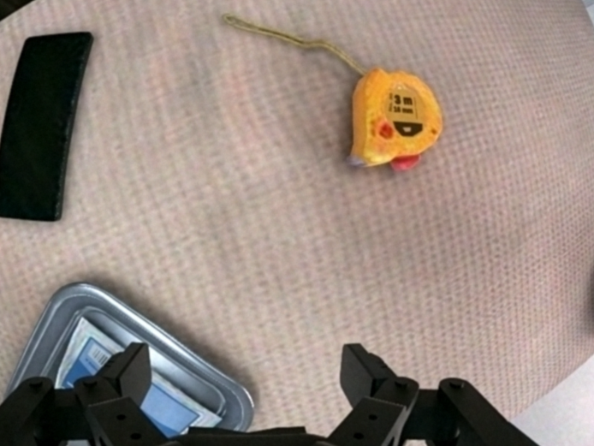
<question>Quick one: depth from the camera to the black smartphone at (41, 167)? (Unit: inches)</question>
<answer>Around 8.0 in.</answer>
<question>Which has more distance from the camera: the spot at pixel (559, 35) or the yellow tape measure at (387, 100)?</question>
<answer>The spot at pixel (559, 35) sits farther back.</answer>
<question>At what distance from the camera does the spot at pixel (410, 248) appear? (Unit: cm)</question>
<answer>Close to 27.4 cm.</answer>
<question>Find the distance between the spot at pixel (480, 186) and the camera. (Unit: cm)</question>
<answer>It's about 28.6 cm away.</answer>
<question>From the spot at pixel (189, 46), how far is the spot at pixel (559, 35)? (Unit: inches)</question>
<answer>roughly 18.4 in</answer>
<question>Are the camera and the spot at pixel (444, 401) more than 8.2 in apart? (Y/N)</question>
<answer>N</answer>
